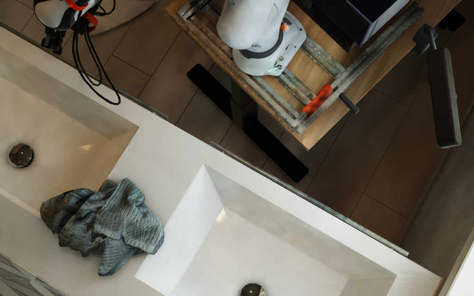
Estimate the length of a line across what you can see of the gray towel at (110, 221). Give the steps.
Actual size ≈ 22.6 cm
Edge pixels: (60, 246), (146, 205)
Size in the image = √((146 - 60)² + (246 - 205)²) = 95 px
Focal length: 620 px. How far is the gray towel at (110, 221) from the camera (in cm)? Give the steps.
Distance from the camera = focal length · actual size / size in the image = 620 · 22.6 / 95 = 147.5 cm
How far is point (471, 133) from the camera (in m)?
2.18
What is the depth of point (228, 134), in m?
2.54
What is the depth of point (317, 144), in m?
2.52
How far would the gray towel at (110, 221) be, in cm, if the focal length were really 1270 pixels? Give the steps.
Distance from the camera = focal length · actual size / size in the image = 1270 · 22.6 / 95 = 302.1 cm
